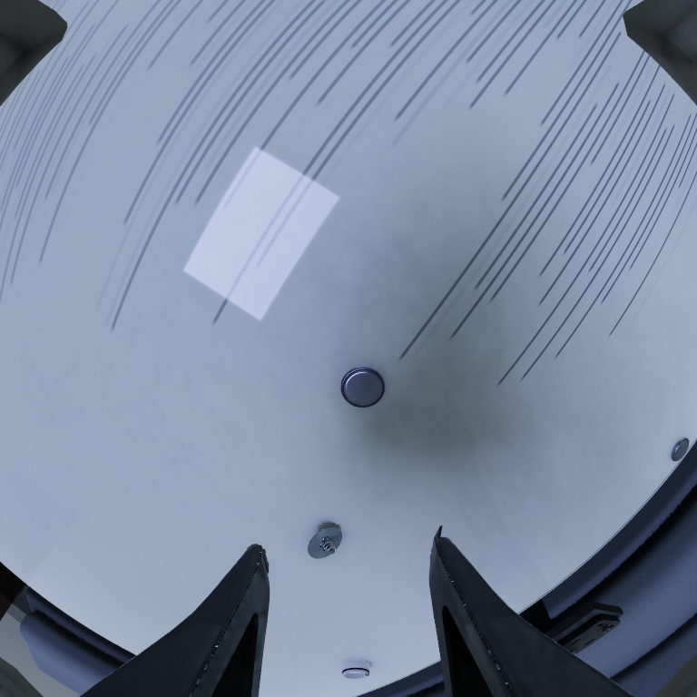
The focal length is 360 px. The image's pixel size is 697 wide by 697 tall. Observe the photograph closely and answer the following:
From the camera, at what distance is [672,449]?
0.580ft

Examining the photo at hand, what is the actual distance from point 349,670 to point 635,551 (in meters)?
0.605

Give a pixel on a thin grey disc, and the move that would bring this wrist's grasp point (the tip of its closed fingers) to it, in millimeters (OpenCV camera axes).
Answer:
[320, 549], offset (-16, 56, 94)

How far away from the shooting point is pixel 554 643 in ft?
0.133

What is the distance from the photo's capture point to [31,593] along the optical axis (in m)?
0.601

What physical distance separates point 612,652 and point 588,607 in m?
0.472

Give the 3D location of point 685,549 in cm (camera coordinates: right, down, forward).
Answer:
(58.2, 34.7, 35.0)

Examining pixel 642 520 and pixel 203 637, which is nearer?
pixel 203 637

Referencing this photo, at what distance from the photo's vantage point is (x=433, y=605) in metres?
0.080

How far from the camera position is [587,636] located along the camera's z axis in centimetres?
25.2

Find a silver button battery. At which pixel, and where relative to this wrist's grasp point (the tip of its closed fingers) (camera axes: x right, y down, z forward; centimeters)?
(357, 385), offset (0.4, -4.3, 6.8)

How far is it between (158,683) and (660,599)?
765mm

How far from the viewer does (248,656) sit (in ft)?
0.214

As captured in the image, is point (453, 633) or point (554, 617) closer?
point (453, 633)

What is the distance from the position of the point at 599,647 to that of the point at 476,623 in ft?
2.467

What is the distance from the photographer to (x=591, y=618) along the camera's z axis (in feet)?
0.820

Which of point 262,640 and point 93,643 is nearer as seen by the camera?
point 262,640

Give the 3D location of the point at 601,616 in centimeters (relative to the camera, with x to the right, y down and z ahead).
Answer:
(27.8, 29.5, 24.5)

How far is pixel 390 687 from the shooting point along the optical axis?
68.9 centimetres
